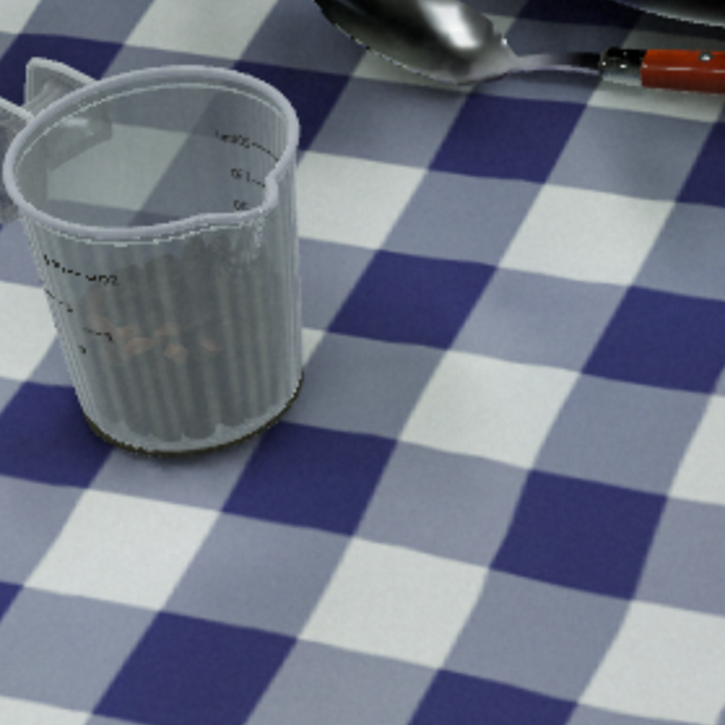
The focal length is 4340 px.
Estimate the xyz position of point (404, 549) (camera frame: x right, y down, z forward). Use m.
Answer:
(0.011, 0.051, 1.193)

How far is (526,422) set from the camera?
1233 millimetres

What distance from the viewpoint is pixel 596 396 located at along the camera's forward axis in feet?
4.07

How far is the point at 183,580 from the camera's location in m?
1.19

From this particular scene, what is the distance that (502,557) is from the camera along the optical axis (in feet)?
3.89

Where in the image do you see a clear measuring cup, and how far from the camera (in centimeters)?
(214, 336), 120.9 centimeters

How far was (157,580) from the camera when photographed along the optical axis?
1194 millimetres

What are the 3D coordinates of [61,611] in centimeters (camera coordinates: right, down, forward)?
(-8.3, 6.8, 118.8)

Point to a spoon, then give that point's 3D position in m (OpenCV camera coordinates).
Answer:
(474, 50), at (0.036, -0.100, 1.388)

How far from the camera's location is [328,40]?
1.41 metres

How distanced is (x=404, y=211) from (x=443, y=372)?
0.08 meters

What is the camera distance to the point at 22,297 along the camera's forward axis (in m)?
1.31

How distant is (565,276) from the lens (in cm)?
128.7
